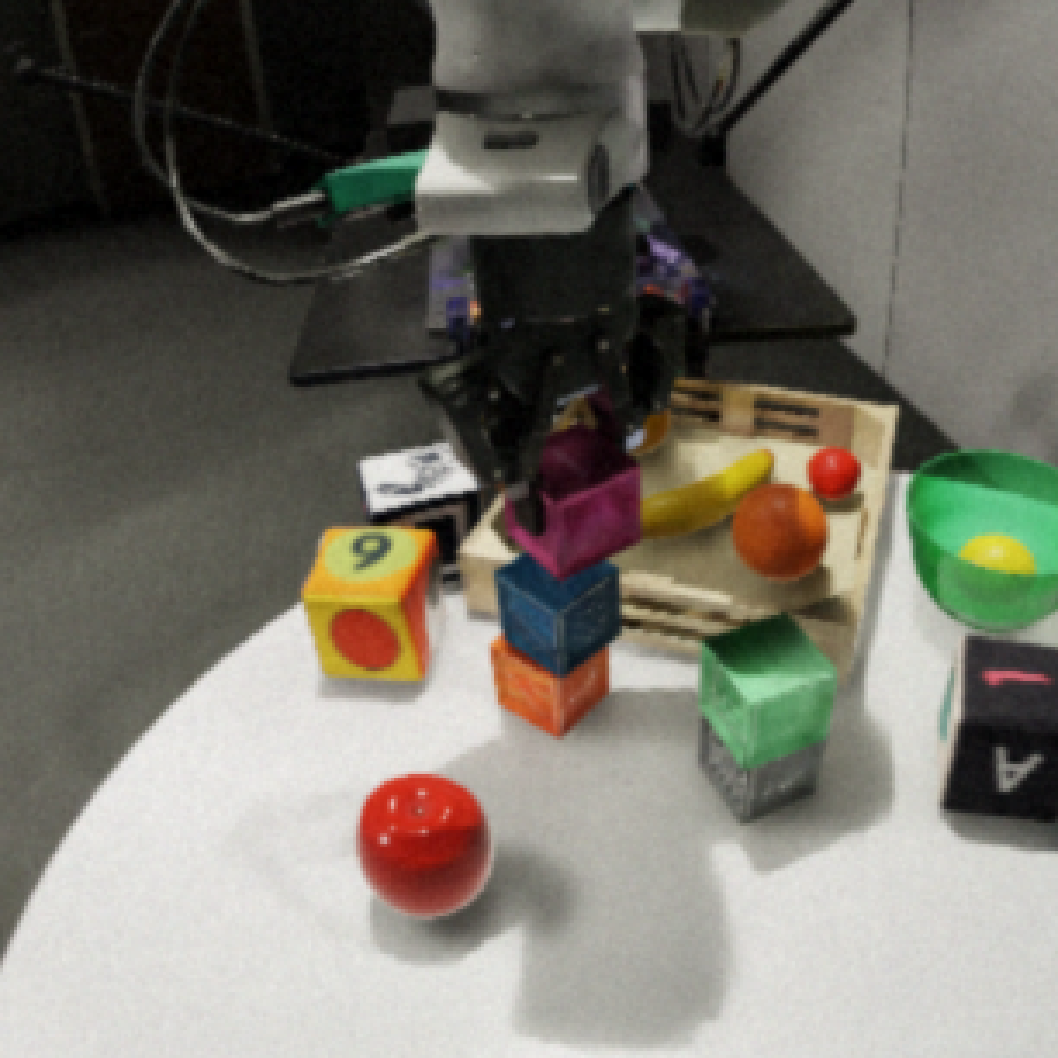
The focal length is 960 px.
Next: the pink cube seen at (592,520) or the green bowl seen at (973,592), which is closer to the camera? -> The pink cube sits closer.
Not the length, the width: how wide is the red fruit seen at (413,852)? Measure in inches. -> The red fruit seen at (413,852): about 2.8 inches.
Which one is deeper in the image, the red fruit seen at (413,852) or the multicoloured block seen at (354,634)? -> The multicoloured block, by depth.
